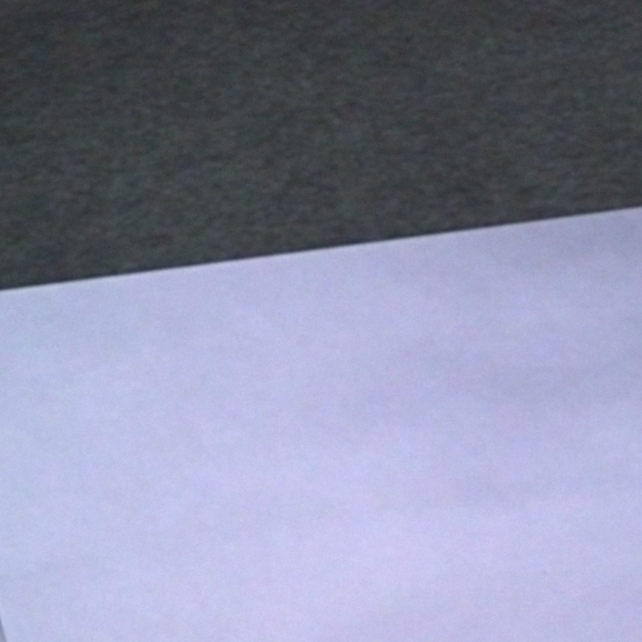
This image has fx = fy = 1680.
Q1. How far does the spot at pixel x=105, y=617 lie from the point of view of this shot? Round it.
A1. 48cm.

Q2. I want to know how far the spot at pixel x=427, y=441 is from the camera. Round it.
A2. 54cm.

Q3. If you measured straight from the spot at pixel x=427, y=441 to the spot at pixel x=249, y=408 with a ruler, what would you get? Round it.
A3. 7cm.

Q4. Under 100cm from the camera, the spot at pixel x=636, y=406?
A4. Yes.

Q5. I'd like to know the distance between the spot at pixel x=105, y=617 and the spot at pixel x=216, y=494. Round it.
A5. 6cm.

Q6. Depth to the spot at pixel x=62, y=493, please. Round it.
A6. 54cm.

Q7. how far is it the spot at pixel x=62, y=493 to the spot at pixel x=207, y=538
Round it.
A7. 6cm.

